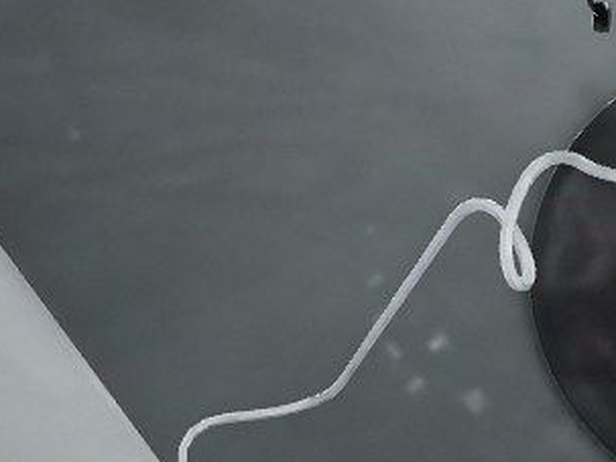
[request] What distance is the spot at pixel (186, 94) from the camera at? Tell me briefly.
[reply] Roughly 136 centimetres from the viewpoint.
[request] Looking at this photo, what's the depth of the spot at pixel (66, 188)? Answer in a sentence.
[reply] The spot at pixel (66, 188) sits about 135 centimetres away.
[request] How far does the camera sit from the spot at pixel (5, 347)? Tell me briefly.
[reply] 103 centimetres, roughly.
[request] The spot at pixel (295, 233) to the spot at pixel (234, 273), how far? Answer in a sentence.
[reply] They're about 6 centimetres apart.
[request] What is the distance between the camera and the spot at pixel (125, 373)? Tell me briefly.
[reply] Around 128 centimetres.
